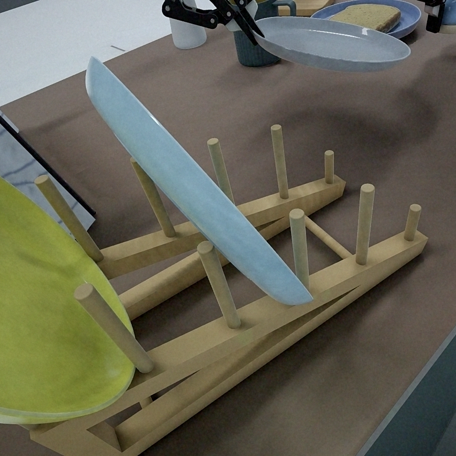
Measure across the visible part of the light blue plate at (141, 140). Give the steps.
Physical size ≈ 14.5 cm
Opposite edges: (86, 74), (295, 304)
Apparent size = √((295 - 86)² + (304 - 74)²) = 311 px
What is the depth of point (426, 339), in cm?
27.6
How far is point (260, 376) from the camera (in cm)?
27.4
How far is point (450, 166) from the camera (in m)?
0.404
